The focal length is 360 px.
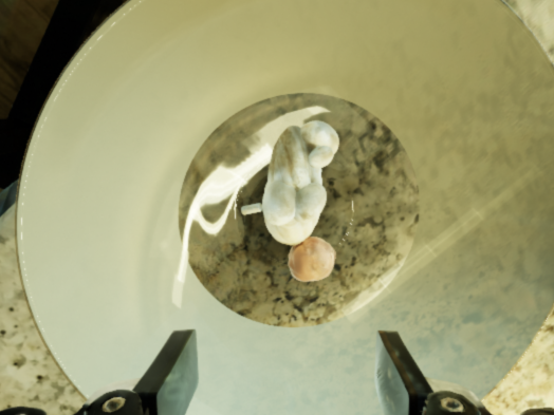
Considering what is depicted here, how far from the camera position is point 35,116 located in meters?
1.01

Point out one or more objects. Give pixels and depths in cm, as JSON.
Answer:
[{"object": "white garlic bulb", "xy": [300, 207], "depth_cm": 22.6}, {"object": "shallot", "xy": [316, 261], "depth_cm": 24.7}]

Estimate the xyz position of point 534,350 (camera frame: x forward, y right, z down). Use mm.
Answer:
(342, 258, 143)

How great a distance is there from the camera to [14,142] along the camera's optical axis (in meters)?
0.96

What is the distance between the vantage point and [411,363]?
99 millimetres

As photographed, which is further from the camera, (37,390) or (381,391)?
(37,390)

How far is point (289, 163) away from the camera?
23.1 centimetres

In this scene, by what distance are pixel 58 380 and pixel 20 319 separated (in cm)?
6.2

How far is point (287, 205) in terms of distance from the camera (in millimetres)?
226

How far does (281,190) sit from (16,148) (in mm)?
1034

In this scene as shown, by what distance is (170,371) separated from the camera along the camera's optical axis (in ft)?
0.32

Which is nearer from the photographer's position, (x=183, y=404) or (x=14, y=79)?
(x=183, y=404)

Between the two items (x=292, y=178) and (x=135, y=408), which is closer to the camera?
(x=135, y=408)

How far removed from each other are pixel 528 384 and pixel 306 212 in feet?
1.08

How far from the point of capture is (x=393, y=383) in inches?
3.84

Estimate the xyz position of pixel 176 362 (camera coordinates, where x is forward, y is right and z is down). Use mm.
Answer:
(103, -29, 45)

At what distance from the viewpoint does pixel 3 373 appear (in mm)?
295

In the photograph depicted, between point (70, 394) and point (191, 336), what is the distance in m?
0.26
